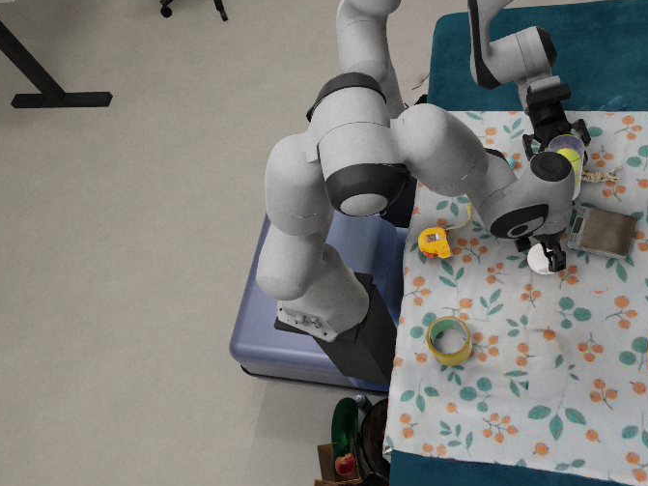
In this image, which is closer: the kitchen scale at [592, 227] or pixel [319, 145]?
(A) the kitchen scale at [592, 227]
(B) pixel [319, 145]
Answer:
B
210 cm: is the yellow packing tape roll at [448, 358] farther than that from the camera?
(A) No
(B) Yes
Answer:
A
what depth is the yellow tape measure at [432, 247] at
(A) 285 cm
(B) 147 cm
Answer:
B
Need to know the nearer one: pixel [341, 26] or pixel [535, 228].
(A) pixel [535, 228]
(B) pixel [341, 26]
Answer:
A
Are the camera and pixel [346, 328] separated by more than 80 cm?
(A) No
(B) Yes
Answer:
B
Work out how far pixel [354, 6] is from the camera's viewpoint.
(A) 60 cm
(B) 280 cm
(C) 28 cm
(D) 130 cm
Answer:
D
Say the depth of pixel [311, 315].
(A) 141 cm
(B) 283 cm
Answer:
A
